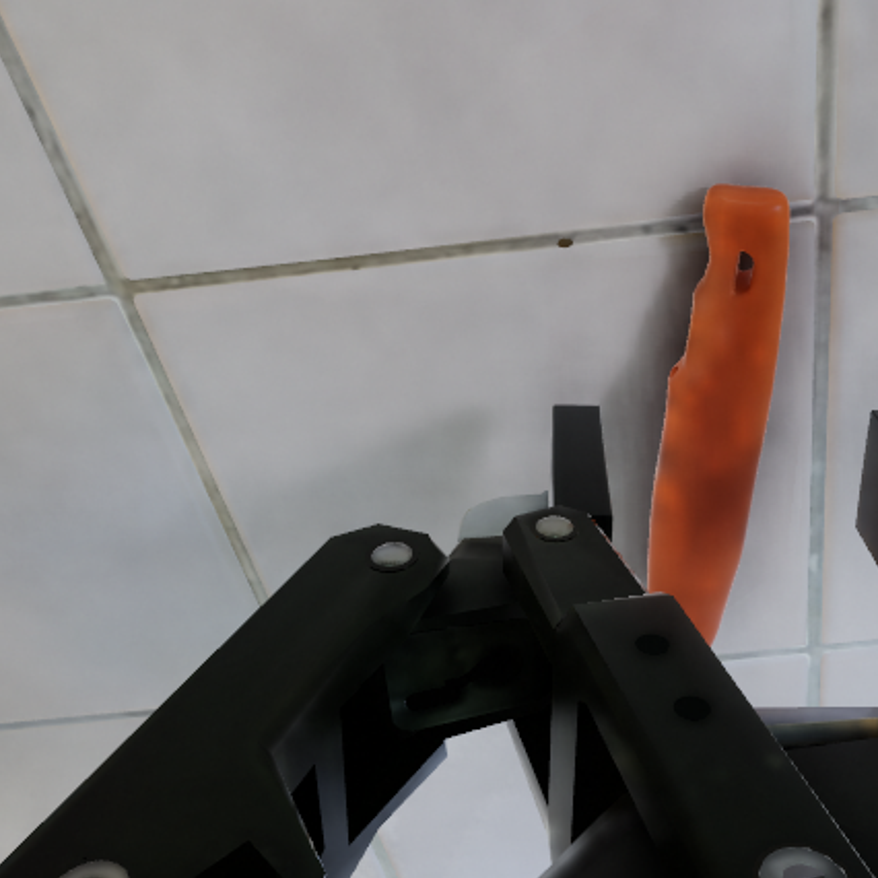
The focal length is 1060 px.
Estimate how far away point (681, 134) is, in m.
0.155
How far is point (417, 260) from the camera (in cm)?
16.7
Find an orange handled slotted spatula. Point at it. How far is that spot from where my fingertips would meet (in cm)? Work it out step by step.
Where the fingertips would meet: pixel (731, 459), depth ≈ 17.3 cm
Orange handled slotted spatula: pixel (707, 505), depth ≈ 18.1 cm
Ahead = object depth - fingertip depth = 18.1 - 17.3 = 0.8 cm
Right of the fingertips ≈ -0.3 cm
Down from the fingertips ≈ 0.9 cm
Total distance = √(ahead² + right² + down²) = √(0.8² + (-0.3)² + 0.9²) = 1.2 cm
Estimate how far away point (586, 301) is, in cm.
17.2
